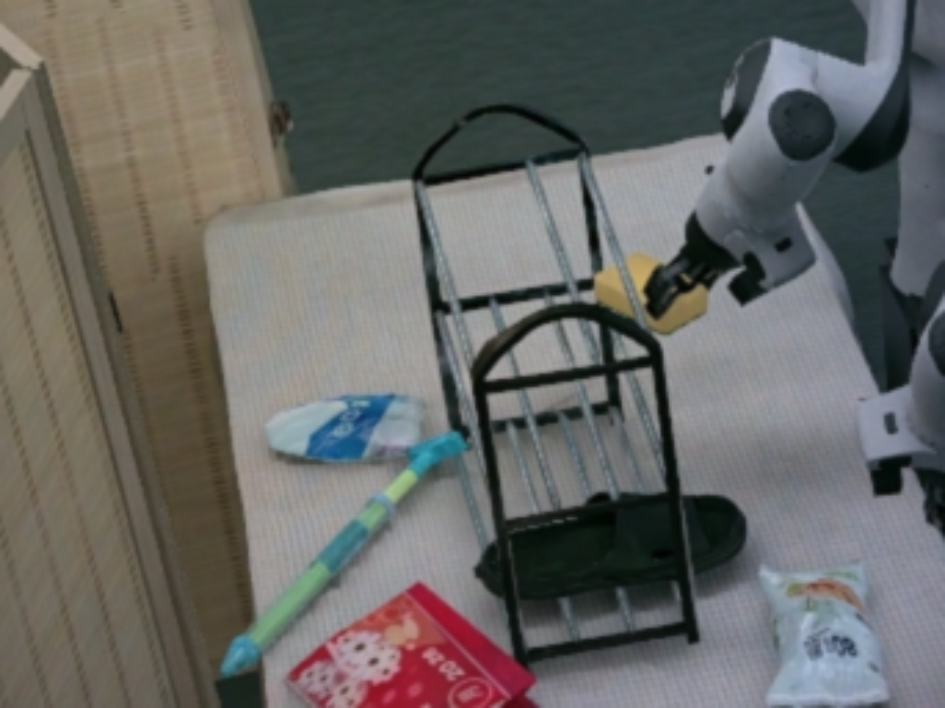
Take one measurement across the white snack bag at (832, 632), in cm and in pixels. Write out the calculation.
True size: about 9.7 cm
Edge pixels: (774, 639), (872, 628)
Apparent size = sqrt((872 - 774)^2 + (639 - 628)^2) = 99 px
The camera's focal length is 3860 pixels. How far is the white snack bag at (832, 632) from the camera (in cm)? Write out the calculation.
Distance from the camera = focal length * true size / apparent size = 3860 * 9.7 / 99 = 378.2 cm
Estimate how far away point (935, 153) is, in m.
4.182
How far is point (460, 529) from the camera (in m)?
4.044
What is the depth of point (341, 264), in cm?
453.8
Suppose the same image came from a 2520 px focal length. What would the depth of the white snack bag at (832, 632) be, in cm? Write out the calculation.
Distance from the camera = focal length * true size / apparent size = 2520 * 9.7 / 99 = 246.9 cm
